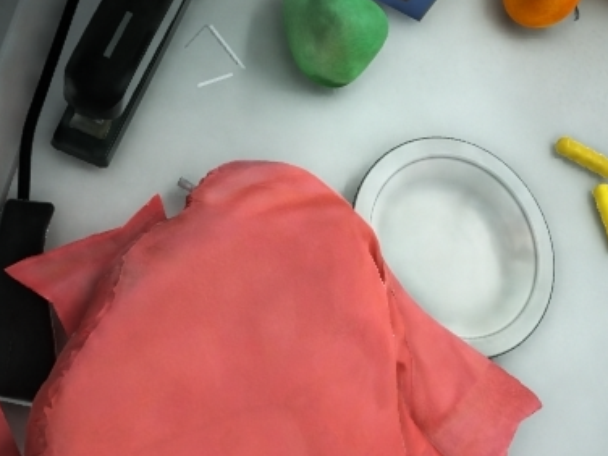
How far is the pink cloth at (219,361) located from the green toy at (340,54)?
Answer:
approx. 221 millimeters
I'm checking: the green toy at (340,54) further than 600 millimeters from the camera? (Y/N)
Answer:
N
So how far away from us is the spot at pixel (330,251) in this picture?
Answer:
approx. 329 millimeters
